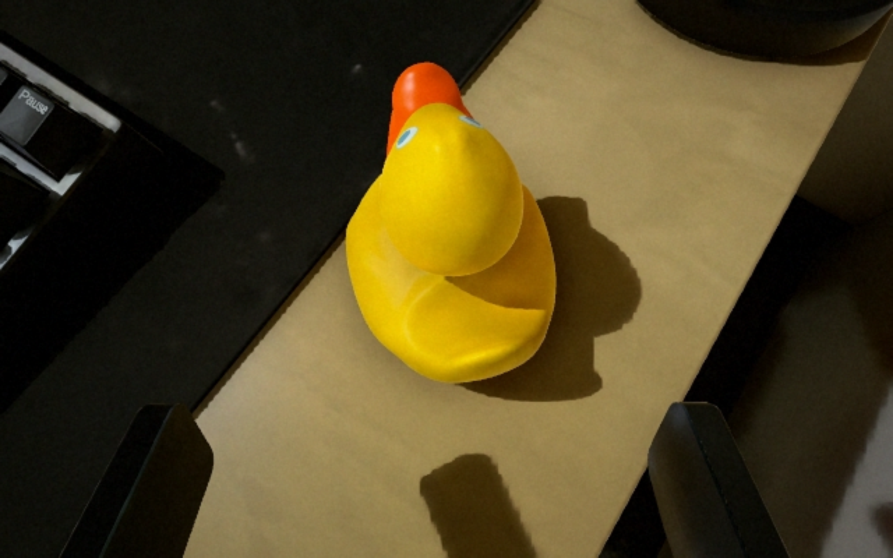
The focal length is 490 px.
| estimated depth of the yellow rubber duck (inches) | 4.6 |
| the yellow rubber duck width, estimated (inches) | 2.3 |
